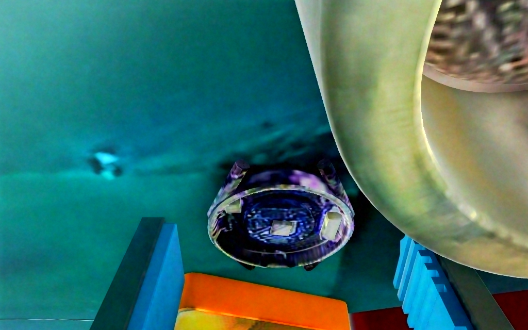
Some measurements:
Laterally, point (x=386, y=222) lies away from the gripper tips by 3.2 centimeters right.
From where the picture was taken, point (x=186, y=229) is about 12.4 centimeters away.
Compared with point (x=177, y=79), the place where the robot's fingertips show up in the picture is lower.
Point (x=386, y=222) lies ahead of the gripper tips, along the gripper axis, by 2.0 centimeters.
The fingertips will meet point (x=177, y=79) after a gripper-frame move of 2.6 centimeters left, 4.6 centimeters up and 0.5 centimeters forward.
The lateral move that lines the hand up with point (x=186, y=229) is 3.2 centimeters left.
